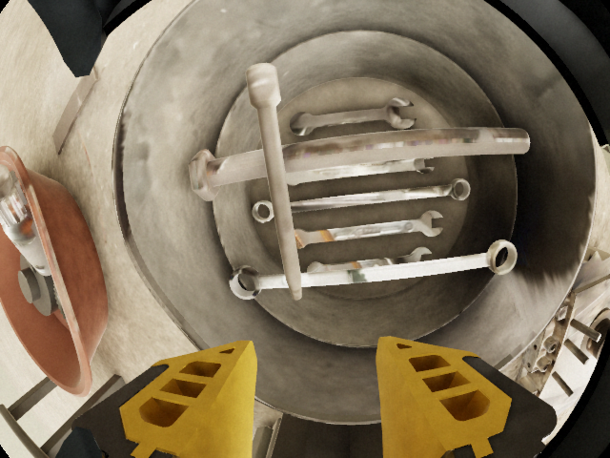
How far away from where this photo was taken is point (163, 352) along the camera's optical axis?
1.178 feet

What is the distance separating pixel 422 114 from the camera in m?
0.23

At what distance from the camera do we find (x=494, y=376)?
0.04 metres

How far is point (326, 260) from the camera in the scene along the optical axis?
0.28 metres

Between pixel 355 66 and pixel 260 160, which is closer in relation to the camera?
pixel 260 160

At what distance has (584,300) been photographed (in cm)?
19.1

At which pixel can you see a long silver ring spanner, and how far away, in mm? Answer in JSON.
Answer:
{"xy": [446, 264], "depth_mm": 188}

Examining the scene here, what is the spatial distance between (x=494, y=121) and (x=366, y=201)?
0.15 meters

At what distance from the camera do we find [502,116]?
170mm

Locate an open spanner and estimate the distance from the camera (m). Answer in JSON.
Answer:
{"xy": [304, 238], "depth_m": 0.269}

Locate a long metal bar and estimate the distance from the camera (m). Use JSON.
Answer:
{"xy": [358, 155], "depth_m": 0.171}

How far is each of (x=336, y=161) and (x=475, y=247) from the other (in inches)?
6.76

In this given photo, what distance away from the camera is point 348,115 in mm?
238

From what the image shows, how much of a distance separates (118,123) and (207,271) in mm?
142

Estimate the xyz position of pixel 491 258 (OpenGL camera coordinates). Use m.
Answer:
(0.158, -0.025, -0.178)

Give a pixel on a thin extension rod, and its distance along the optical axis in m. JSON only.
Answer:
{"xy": [268, 93], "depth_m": 0.145}

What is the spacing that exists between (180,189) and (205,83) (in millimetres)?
90

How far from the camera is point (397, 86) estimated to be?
9.02 inches

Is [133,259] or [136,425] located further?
[133,259]

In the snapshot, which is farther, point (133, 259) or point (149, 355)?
point (149, 355)

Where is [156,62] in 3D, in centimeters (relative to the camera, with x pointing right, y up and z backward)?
(-9.1, 10.2, -11.6)

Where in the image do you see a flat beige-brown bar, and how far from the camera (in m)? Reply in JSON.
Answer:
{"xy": [88, 87], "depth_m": 0.272}
